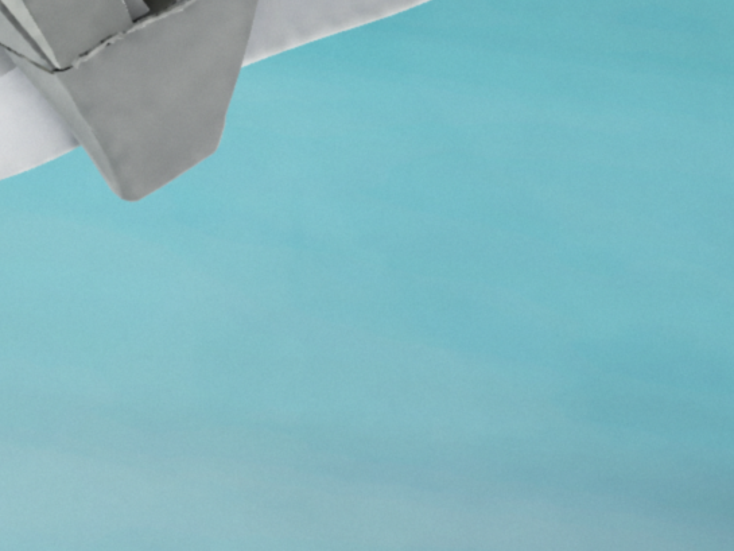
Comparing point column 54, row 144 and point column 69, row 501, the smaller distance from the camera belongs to point column 54, row 144.
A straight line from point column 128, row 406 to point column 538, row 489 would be 62 millimeters long.
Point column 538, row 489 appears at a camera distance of 493 millimeters.
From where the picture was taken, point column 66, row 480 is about 480 millimeters away.
